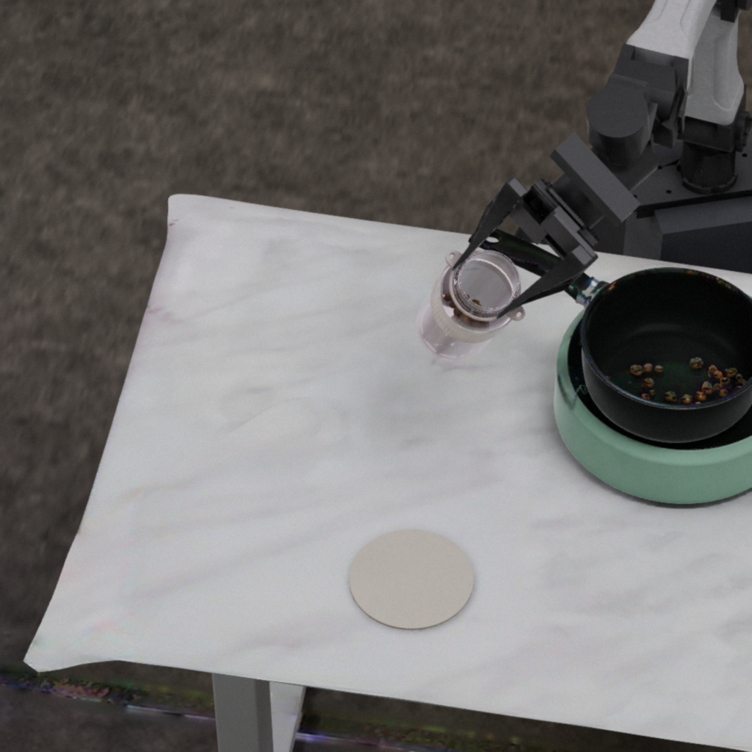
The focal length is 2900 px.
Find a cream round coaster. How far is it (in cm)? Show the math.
Location: (398, 587)
Edges: (349, 579), (473, 579)
Apparent size = 473 − 349 = 124 px
Physical size ≈ 12.6 cm
Distance = focal length × physical size / apparent size = 2900 × 12.6 / 124 = 294.7 cm
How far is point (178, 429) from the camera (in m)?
3.070
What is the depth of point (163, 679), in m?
3.736
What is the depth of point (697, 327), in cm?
303.4
